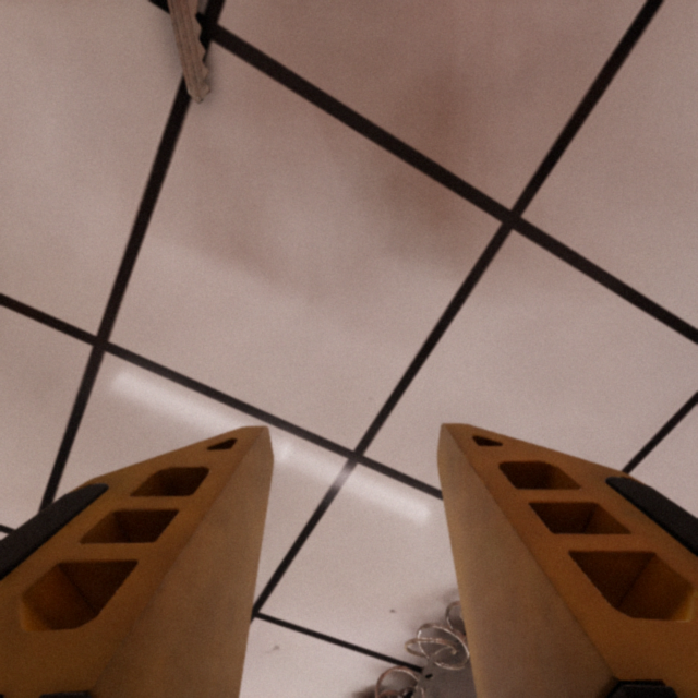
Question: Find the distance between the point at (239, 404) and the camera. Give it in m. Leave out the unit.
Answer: 0.140

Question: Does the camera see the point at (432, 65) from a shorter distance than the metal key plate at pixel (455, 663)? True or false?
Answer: true

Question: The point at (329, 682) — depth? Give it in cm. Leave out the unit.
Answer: 20.0

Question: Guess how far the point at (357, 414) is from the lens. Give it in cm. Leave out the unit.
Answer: 14.3

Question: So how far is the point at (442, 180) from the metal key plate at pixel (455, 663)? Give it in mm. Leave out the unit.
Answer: 208

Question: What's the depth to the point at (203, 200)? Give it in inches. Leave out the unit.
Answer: 4.5

